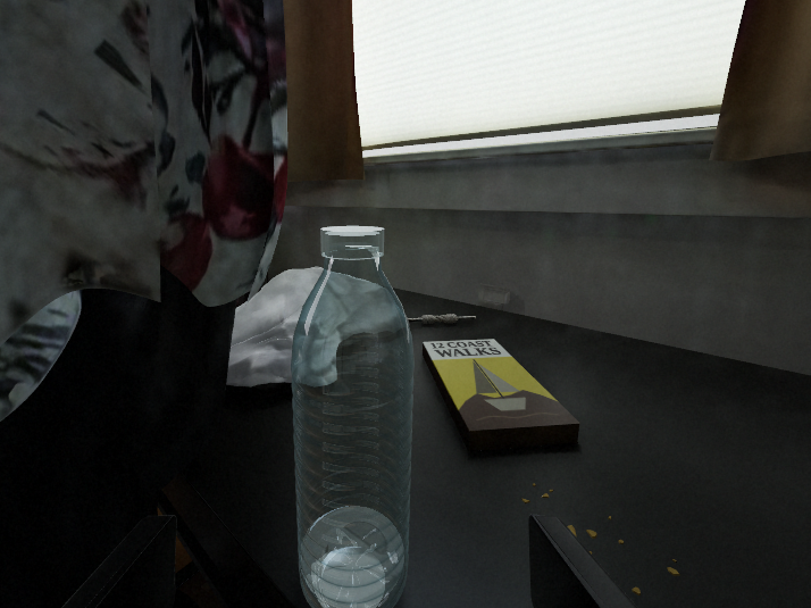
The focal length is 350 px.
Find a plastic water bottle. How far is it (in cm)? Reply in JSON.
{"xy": [358, 434], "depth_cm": 14.8}
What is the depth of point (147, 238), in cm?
15.3
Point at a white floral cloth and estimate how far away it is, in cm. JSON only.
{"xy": [14, 48], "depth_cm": 10.9}
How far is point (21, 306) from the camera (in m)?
0.112
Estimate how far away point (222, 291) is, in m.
0.186
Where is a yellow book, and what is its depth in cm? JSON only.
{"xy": [495, 385], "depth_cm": 36.5}
